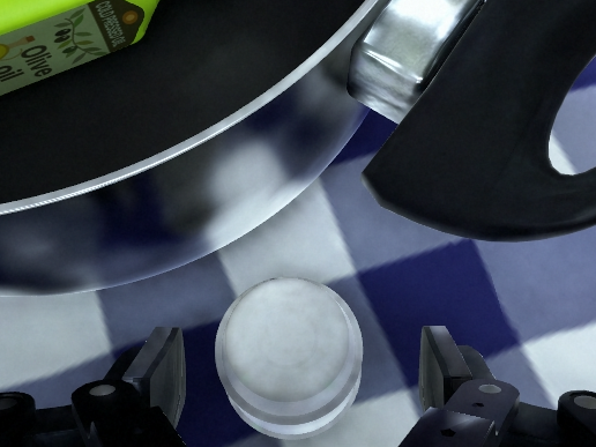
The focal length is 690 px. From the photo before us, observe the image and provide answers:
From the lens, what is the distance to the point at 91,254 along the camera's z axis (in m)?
0.17

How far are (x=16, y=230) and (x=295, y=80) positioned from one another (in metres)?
0.07

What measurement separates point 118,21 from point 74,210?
12.1 cm

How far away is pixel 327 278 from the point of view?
23.5 centimetres

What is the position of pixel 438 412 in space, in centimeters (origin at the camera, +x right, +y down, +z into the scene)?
(2.5, 3.4, 12.1)

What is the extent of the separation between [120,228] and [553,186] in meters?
0.09

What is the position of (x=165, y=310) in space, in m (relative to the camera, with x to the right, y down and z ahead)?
(-0.044, 0.029, 0.232)

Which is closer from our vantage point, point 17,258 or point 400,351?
point 17,258

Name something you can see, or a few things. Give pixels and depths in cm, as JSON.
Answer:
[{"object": "white container", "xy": [289, 384], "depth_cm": 15.6}]

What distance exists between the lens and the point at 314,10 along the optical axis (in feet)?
0.86

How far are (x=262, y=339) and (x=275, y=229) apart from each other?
0.09 m

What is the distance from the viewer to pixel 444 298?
23.2cm

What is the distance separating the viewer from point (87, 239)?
6.20 inches

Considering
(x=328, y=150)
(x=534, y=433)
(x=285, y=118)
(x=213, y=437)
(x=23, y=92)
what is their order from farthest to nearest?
(x=23, y=92)
(x=213, y=437)
(x=328, y=150)
(x=285, y=118)
(x=534, y=433)

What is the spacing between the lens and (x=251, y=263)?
0.24 meters

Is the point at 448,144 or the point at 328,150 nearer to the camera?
the point at 448,144

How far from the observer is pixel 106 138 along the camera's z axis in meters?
0.25

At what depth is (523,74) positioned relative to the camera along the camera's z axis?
140 millimetres
